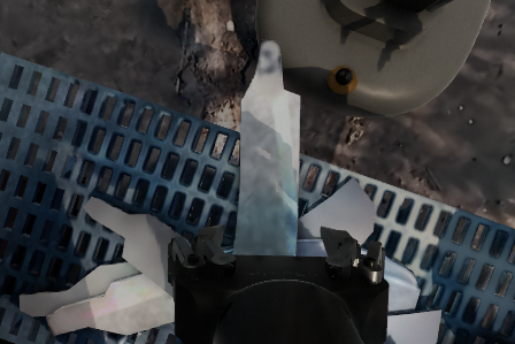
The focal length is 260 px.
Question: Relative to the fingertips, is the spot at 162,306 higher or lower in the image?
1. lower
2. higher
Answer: 1

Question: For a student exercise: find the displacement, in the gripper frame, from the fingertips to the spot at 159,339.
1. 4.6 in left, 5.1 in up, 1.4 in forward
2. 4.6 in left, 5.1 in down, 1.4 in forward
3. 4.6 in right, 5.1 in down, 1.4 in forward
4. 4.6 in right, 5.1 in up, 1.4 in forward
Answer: 2

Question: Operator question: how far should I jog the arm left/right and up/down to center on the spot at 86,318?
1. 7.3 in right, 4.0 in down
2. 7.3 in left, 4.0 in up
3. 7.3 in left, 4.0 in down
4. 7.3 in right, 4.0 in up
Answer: 3

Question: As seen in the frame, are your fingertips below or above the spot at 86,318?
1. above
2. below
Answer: 1

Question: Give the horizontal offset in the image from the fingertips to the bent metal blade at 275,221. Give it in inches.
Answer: 0.2 in right

